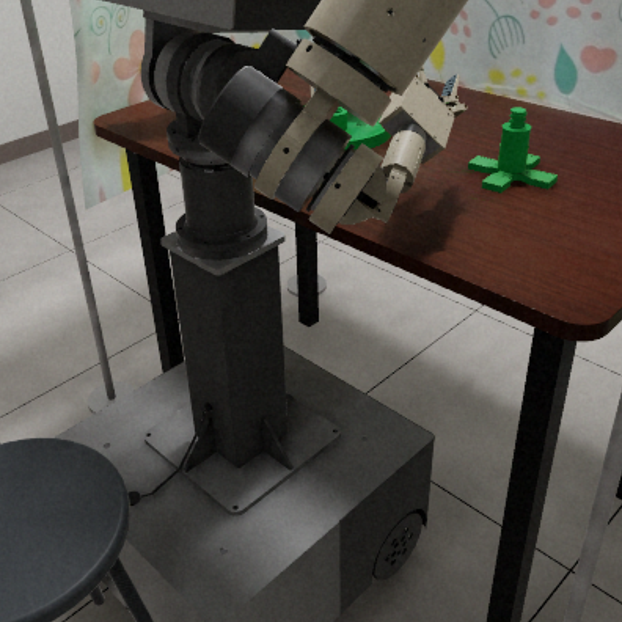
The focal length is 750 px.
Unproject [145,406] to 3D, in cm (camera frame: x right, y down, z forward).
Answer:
(-31.3, 17.9, 141.0)

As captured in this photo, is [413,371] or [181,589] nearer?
[181,589]

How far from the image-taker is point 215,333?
3.683 feet

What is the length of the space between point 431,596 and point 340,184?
1.059m

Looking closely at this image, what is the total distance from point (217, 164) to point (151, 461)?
0.567 m

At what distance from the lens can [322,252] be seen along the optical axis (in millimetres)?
2448

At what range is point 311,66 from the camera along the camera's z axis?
0.572 metres

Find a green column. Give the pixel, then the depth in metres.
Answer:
[509,154], 1.135 metres

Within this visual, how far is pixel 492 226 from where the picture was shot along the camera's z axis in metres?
1.040

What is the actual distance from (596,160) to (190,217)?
65.1cm

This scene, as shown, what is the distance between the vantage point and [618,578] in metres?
1.448

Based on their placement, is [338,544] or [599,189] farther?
[338,544]

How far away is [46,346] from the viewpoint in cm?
206.3

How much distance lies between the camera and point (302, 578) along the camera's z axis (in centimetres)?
117.0

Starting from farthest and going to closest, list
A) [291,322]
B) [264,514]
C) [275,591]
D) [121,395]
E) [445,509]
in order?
[291,322] > [121,395] > [445,509] > [264,514] > [275,591]

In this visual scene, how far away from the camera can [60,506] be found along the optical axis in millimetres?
1011

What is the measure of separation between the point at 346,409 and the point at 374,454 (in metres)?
0.122

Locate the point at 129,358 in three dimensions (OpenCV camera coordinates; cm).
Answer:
(-49.0, 12.9, 201.0)
